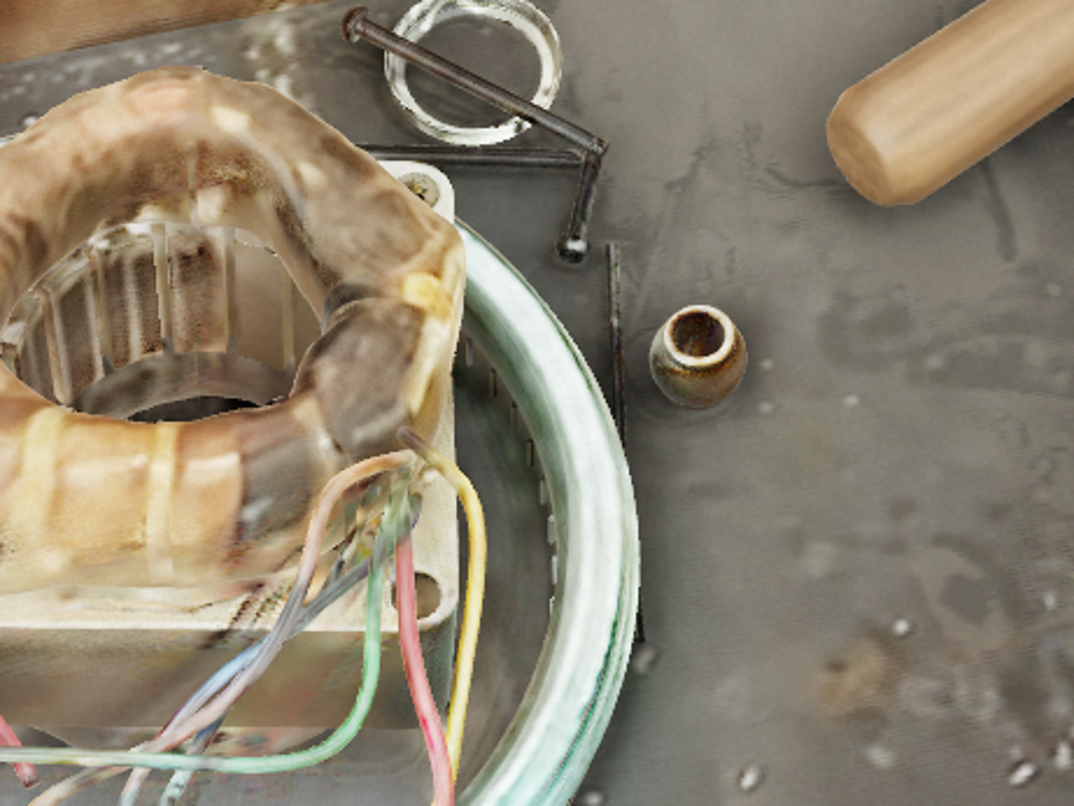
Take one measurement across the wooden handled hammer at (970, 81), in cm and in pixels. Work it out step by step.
Actual size ≈ 2.1 cm
Endpoints: (938, 30), (1008, 140)
Size in pixels = sqrt((1008 - 938)^2 + (140 - 30)^2) = 130 px
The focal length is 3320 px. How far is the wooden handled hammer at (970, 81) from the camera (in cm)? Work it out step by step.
Distance = focal length * actual size / size in pixels = 3320 * 2.1 / 130 = 53.6 cm
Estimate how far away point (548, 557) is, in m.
0.520
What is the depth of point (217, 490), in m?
0.441
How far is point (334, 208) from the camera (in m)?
0.471
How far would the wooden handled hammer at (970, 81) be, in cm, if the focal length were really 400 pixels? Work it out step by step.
Distance = focal length * actual size / size in pixels = 400 * 2.1 / 130 = 6.5 cm
